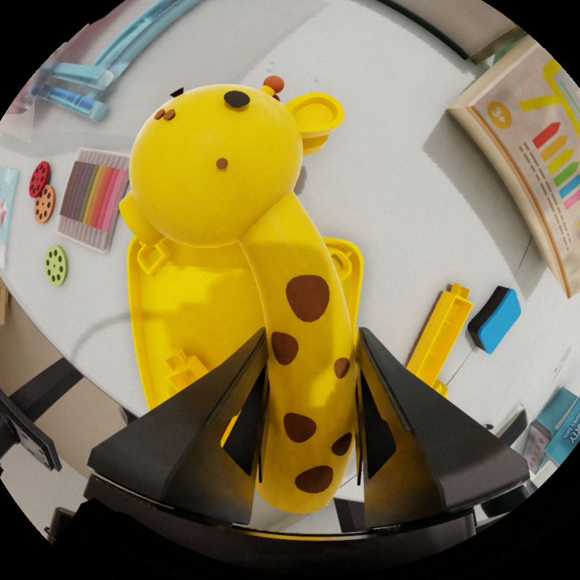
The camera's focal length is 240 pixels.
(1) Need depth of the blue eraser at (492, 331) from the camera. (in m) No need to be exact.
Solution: 0.13 m
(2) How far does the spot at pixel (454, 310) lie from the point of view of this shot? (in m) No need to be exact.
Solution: 0.14 m
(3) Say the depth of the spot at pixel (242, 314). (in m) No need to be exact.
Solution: 0.13 m
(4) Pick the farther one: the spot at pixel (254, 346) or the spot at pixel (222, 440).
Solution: The spot at pixel (222, 440)
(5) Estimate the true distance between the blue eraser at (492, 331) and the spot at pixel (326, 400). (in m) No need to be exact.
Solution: 0.15 m
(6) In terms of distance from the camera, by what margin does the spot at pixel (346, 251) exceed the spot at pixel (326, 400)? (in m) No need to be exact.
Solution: 0.05 m
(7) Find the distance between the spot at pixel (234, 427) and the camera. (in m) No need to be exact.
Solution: 0.08 m
